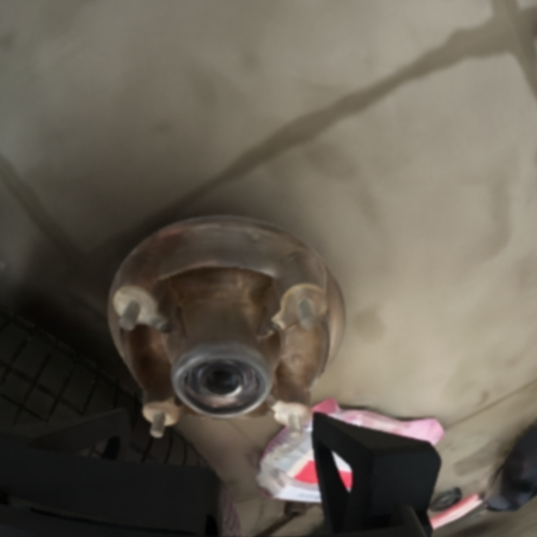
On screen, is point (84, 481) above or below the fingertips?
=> below
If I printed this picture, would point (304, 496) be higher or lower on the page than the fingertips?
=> lower
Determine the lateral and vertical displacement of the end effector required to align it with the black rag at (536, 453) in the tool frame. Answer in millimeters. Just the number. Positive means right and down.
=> 317, 140
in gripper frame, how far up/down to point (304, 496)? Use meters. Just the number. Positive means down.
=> 0.163
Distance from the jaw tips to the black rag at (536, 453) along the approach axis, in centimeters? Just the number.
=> 11.7
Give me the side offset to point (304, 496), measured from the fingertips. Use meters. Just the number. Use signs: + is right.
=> 0.064
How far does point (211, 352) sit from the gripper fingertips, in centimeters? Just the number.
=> 3.3
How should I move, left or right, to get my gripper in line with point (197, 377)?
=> left
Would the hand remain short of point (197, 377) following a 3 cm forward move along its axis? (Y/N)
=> N
